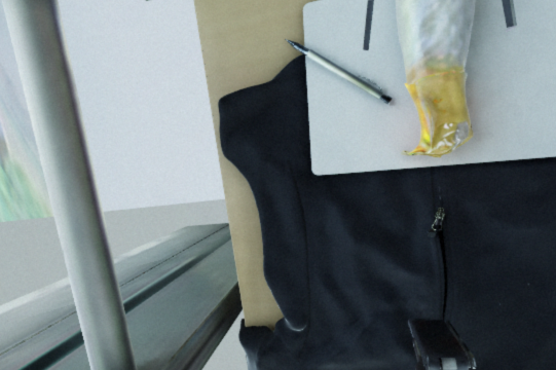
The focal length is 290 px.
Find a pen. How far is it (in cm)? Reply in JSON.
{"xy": [309, 53], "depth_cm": 34.1}
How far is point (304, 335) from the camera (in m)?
0.405
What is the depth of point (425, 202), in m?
0.350
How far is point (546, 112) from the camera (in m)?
0.305
